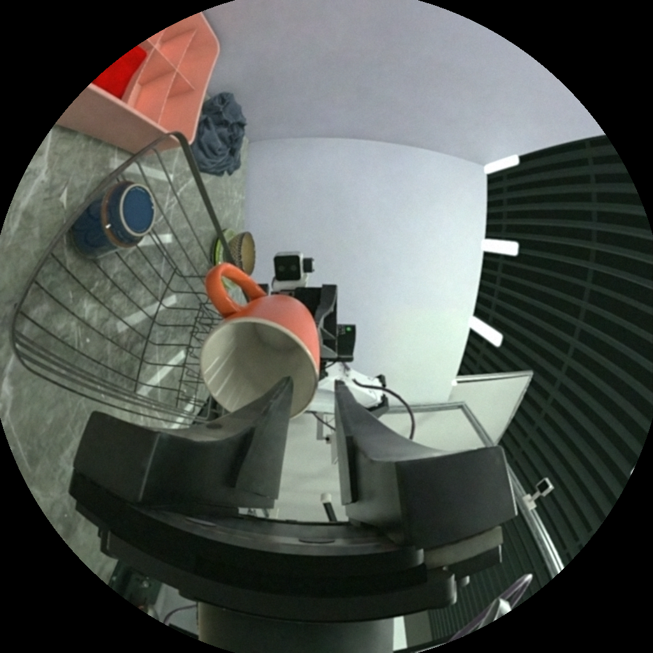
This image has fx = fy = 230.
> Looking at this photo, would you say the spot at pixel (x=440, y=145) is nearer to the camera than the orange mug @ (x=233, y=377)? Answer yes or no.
no
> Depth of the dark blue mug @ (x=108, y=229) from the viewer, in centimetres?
Roughly 11.9 centimetres.
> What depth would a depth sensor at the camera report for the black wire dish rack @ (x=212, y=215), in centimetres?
26.2 centimetres, roughly.
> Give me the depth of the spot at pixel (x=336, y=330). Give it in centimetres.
About 30.0 centimetres from the camera.
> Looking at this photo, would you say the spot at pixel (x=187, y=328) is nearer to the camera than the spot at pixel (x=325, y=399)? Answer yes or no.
yes
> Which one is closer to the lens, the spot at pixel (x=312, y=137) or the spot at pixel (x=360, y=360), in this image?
The spot at pixel (x=312, y=137), I think.
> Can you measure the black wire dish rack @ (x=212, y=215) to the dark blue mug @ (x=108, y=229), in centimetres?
Around 16.0 centimetres, point to point.
